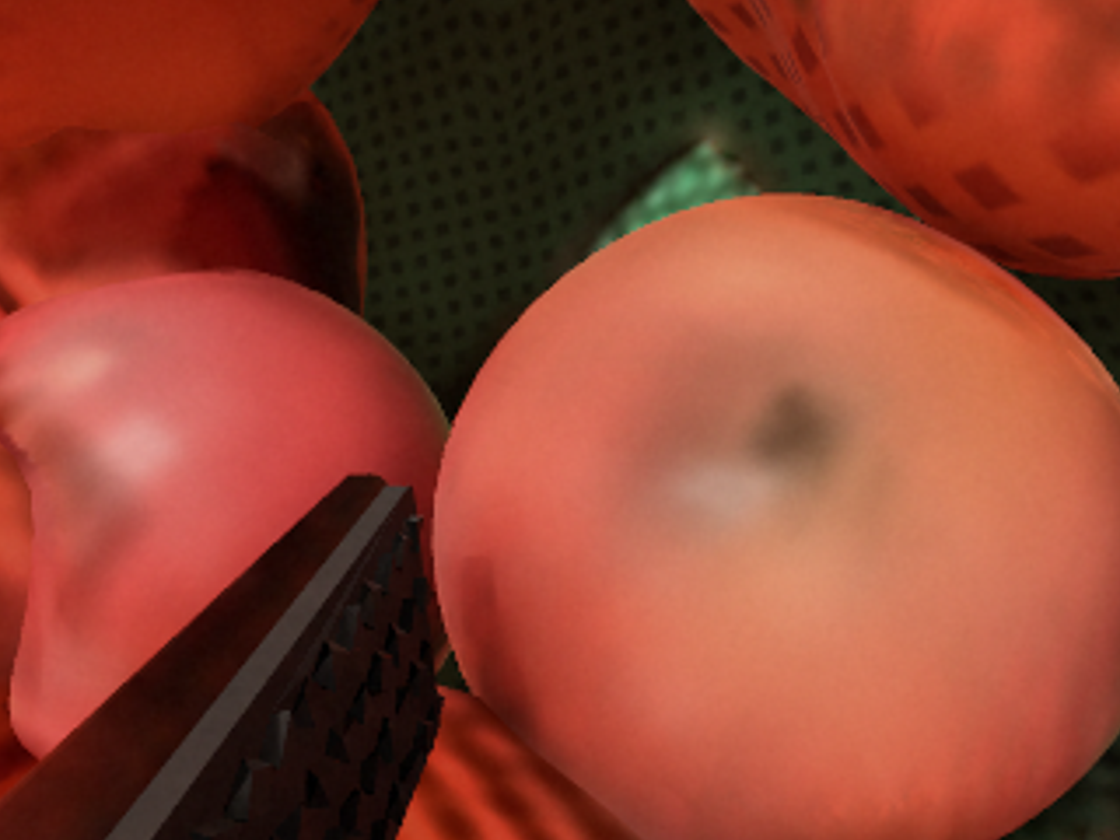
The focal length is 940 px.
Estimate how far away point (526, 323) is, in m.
0.103
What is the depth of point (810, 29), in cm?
9.8
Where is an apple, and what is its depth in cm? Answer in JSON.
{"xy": [740, 621], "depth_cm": 8.0}
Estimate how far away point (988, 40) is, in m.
0.076
